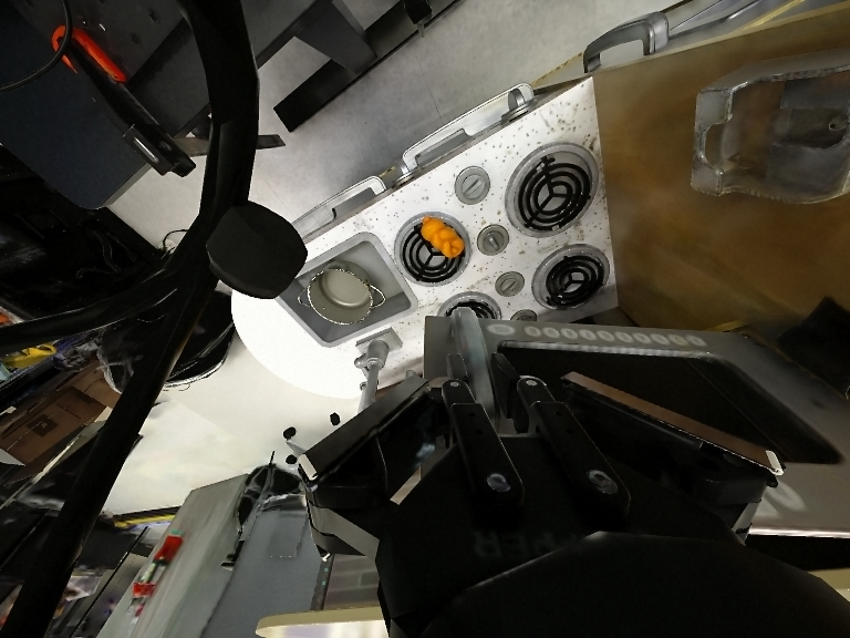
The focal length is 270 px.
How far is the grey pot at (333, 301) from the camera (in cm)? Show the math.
Physical span ≈ 13.6 cm
Edges: (319, 315), (368, 272)
Span in the image = √((368 − 319)² + (315 − 272)²) = 65 px
Distance = focal length × physical span ÷ span in the image = 270 × 13.6 ÷ 65 = 56.5 cm
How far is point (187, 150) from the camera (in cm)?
26.7
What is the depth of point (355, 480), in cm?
7.3
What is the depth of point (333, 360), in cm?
64.1
